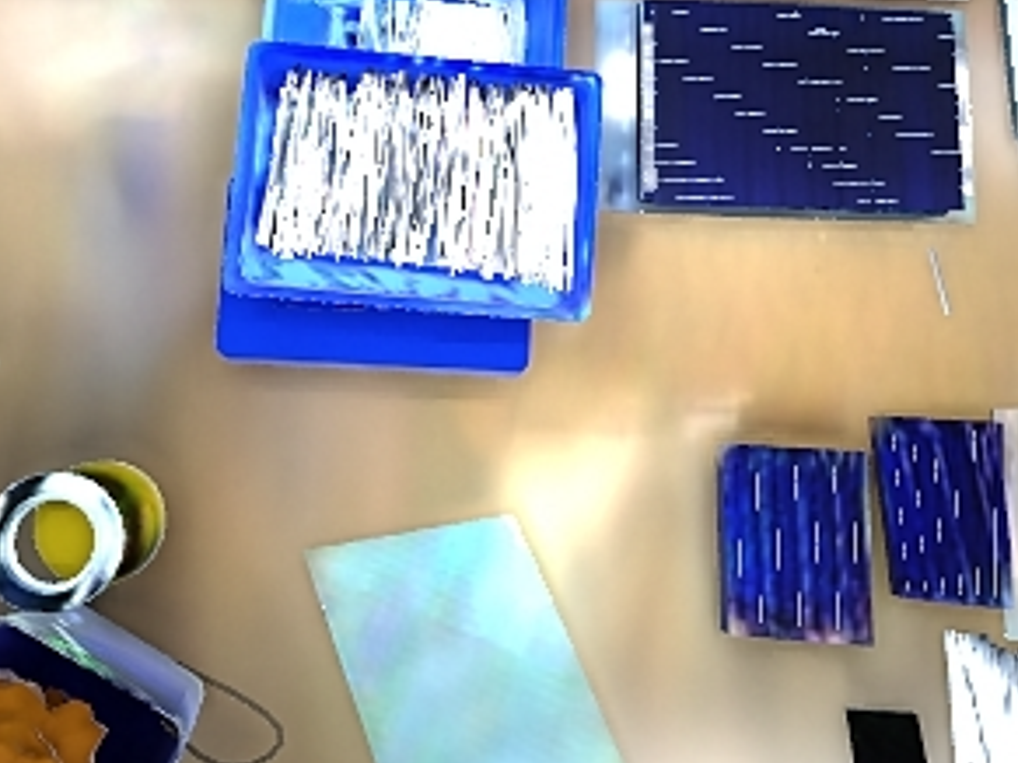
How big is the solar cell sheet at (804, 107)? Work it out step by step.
Physical size ≈ 33.6 cm
Edge pixels: (643, 104), (968, 111)
Size in the image = √((968 - 643)² + (111 - 104)²) = 325 px
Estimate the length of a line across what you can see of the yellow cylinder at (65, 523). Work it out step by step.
Physical size ≈ 11.4 cm
Edge pixels: (40, 472), (99, 591)
Size in the image = √((99 - 40)² + (591 - 472)²) = 133 px
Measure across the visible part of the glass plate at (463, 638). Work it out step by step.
Physical size ≈ 21.1 cm
Edge pixels: (367, 741), (582, 668)
Size in the image = √((582 - 367)² + (741 - 668)²) = 227 px
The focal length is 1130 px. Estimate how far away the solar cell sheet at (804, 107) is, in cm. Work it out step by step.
Distance from the camera = focal length × physical size / size in the image = 1130 × 33.6 / 325 = 116.8 cm
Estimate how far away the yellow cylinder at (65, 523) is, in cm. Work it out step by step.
Distance from the camera = focal length × physical size / size in the image = 1130 × 11.4 / 133 = 96.9 cm
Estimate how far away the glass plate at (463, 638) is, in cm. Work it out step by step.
Distance from the camera = focal length × physical size / size in the image = 1130 × 21.1 / 227 = 105.0 cm
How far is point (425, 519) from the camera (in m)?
1.090
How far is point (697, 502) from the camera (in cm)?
111.1
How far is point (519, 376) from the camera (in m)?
1.118
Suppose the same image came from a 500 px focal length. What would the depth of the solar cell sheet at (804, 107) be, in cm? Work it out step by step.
Distance from the camera = focal length × physical size / size in the image = 500 × 33.6 / 325 = 51.7 cm
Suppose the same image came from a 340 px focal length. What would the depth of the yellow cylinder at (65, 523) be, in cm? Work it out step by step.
Distance from the camera = focal length × physical size / size in the image = 340 × 11.4 / 133 = 29.1 cm
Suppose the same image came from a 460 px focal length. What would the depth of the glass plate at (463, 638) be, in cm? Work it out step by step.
Distance from the camera = focal length × physical size / size in the image = 460 × 21.1 / 227 = 42.8 cm
